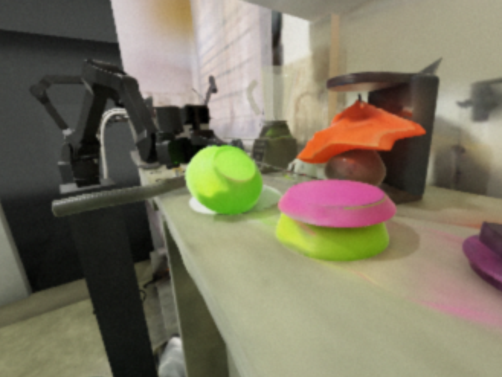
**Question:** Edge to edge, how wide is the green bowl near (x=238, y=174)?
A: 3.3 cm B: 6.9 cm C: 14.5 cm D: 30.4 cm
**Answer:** C: 14.5 cm

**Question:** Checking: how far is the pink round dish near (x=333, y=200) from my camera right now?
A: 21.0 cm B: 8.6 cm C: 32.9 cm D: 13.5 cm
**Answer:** C: 32.9 cm

